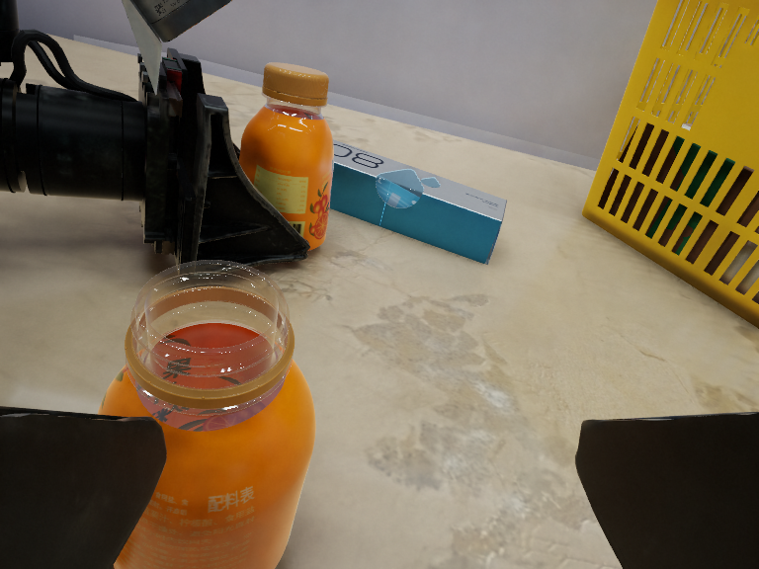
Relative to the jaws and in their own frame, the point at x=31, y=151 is seventeen centimetres to the left, three centimetres up and sixteen centimetres forward.
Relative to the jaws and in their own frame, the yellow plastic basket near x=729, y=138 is twenty-eight centimetres to the right, two centimetres up and thirty-two centimetres forward.
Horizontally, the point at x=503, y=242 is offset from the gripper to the right.
